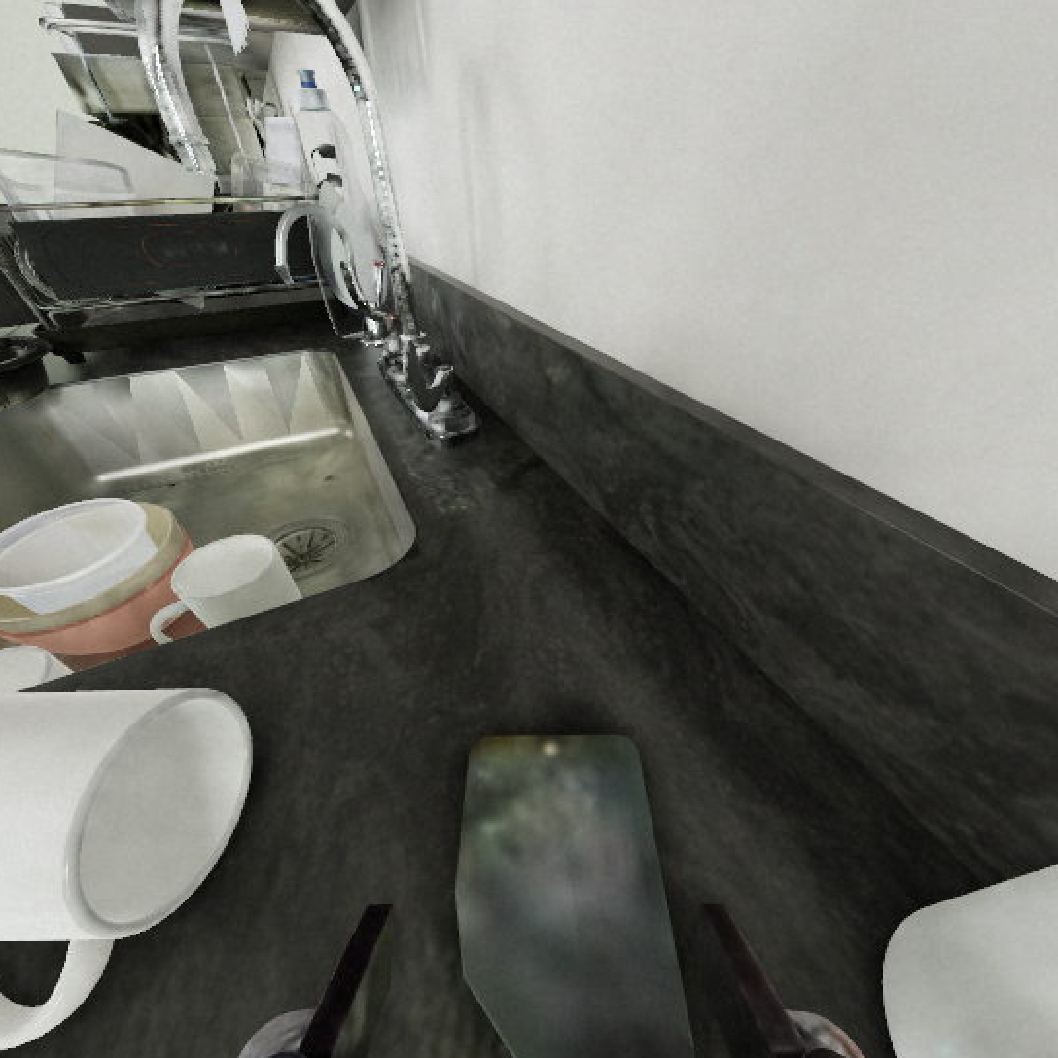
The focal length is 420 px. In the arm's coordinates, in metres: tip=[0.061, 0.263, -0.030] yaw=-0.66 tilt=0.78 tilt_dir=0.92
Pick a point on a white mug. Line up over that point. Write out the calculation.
White mug: pixel (148, 811)
Going straight down, the gripper lands at: (542, 908)
Gap right in the image ≈ -0.156 m
Gap up in the image ≈ 0.031 m
Image right, in the arm's axes = (cos(yaw), sin(yaw)) = (cos(-0.66), sin(-0.66)) = (0.790, -0.613)
Image up, in the arm's axes = (-sin(yaw), cos(yaw)) = (0.613, 0.790)
Move = gap right × image right + gap up × image up = -0.156 × (0.790, -0.613) + 0.031 × (0.613, 0.790) = (-0.104, 0.120) m
New position = tip + move = (0.061, 0.263) + (-0.104, 0.120) = (-0.043, 0.383) m
Length of the move = √((-0.104)² + 0.120²) = 0.159 m
Lined up before moving (within 0.02 m)? 0.159 ≥ 0.02, so no
